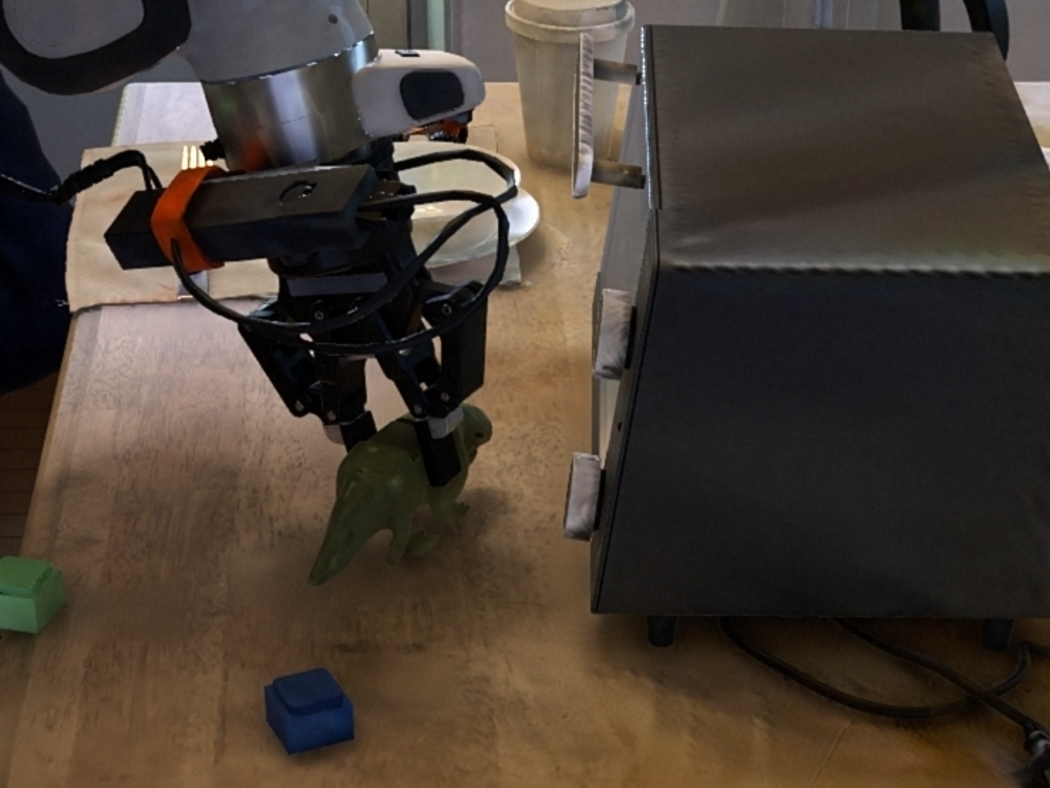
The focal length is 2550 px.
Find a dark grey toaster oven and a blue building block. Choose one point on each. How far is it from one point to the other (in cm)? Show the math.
Dark grey toaster oven: at (747, 297), depth ~ 116.2 cm
Blue building block: at (320, 707), depth ~ 116.2 cm
Offset in the image plane ~ 26.9 cm
Depth offset = 116.2 - 116.2 = 0.0 cm
Total distance = sqrt(offset in the image plane**2 + depth offset**2) = sqrt(26.9**2 + 0.0**2) = 26.9 cm
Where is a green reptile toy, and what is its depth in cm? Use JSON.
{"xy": [394, 464], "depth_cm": 128.3}
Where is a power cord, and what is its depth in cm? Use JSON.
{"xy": [1046, 754], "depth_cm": 115.0}
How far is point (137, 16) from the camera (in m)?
1.185
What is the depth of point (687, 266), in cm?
116.0
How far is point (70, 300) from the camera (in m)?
1.583
